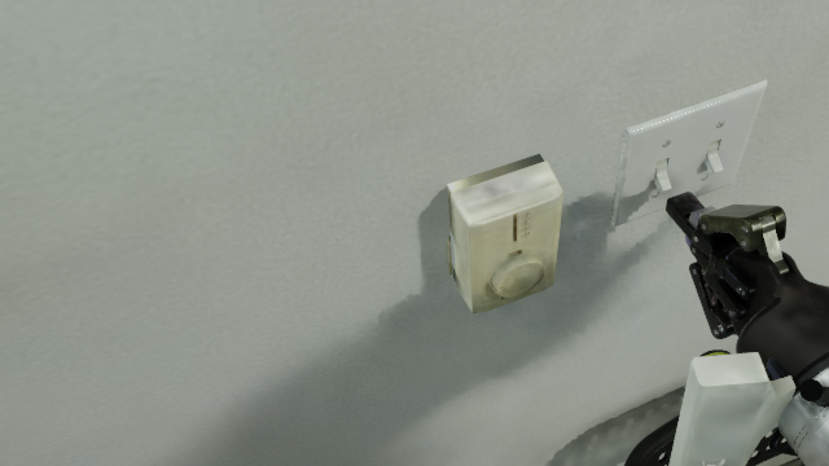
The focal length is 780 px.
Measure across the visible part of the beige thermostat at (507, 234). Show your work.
Real size ≈ 9.0 cm
Endpoints: (447, 254), (560, 217)
Apparent size = √((560 − 447)² + (254 − 217)²) = 119 px
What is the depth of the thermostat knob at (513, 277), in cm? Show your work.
Real size ≈ 4.0 cm
Endpoints: (492, 288), (542, 263)
Apparent size = √((542 − 492)² + (288 − 263)²) = 56 px
Depth = focal length × real size / apparent size = 780 × 4.0 / 56 = 55.7 cm
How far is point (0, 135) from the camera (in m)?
0.385
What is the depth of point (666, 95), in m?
0.544
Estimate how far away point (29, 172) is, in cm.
40.7
